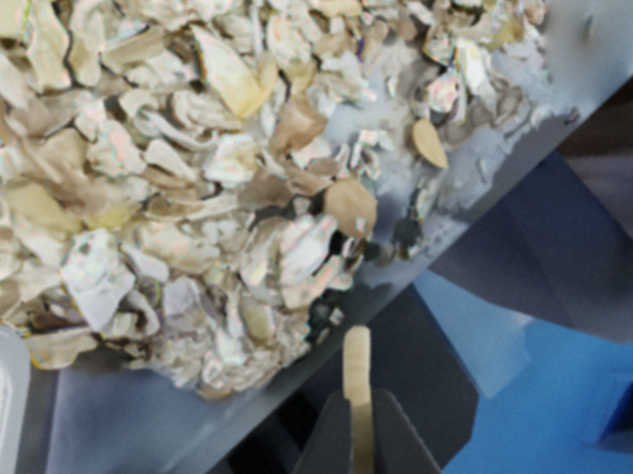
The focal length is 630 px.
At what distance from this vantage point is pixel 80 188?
0.927ft

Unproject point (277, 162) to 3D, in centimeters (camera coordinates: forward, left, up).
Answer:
(32.8, 1.9, 4.0)

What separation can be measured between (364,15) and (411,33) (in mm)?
28

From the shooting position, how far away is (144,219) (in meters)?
0.30

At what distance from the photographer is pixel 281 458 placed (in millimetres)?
1042

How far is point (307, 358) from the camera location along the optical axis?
0.37 meters

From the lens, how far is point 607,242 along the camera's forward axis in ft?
1.77

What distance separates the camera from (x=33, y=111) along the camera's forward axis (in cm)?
27.3

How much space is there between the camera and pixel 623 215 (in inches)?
25.63

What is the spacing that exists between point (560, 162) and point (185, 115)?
1.112ft

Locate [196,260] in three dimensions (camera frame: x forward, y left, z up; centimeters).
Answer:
(32.1, 5.7, -1.0)

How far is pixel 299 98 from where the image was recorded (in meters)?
0.32

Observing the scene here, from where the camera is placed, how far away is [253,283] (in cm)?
33.3

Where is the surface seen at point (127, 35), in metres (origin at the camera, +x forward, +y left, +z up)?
(0.287, 0.085, 0.093)
